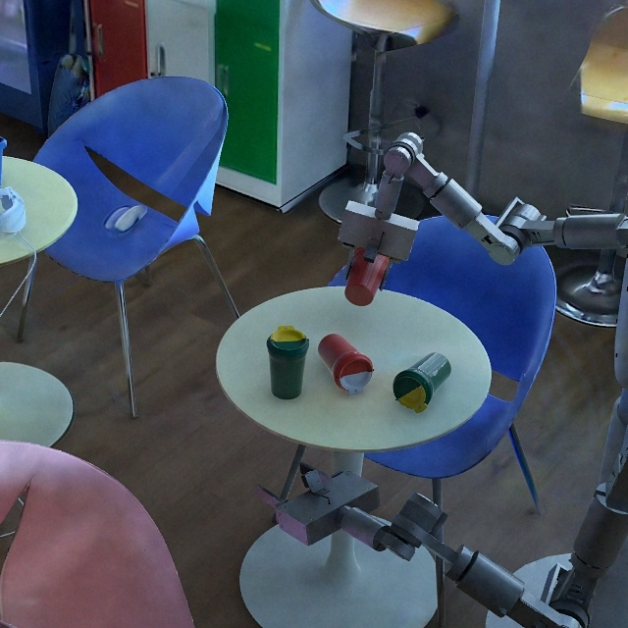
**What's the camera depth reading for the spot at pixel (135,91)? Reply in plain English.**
3.97 meters or so.

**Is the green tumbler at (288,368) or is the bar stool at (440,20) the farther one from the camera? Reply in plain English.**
The bar stool is farther.

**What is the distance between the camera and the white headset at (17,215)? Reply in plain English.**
3.30 meters, roughly.

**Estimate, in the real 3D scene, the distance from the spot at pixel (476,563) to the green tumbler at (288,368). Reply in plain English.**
About 0.72 meters.

